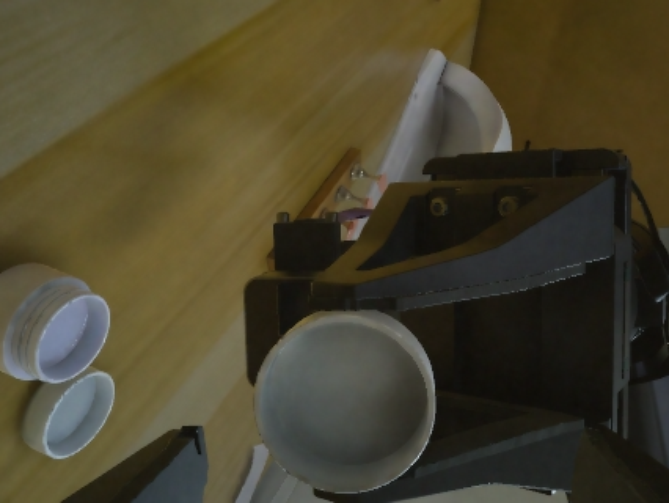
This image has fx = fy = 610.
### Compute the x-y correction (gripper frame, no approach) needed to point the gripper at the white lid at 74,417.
12.3 cm left; 8.5 cm down

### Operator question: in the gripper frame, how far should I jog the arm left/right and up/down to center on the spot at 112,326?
11.3 cm left; 5.9 cm down

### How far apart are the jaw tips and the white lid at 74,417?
18.3 cm

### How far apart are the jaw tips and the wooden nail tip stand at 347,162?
33.0 cm

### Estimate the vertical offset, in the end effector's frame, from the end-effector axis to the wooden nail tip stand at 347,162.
5.4 cm down

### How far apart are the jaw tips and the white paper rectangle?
38.0 cm

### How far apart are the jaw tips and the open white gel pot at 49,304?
12.8 cm

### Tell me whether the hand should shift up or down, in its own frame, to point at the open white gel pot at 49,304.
down

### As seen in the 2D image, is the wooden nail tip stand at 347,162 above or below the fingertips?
above

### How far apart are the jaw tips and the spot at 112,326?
18.2 cm

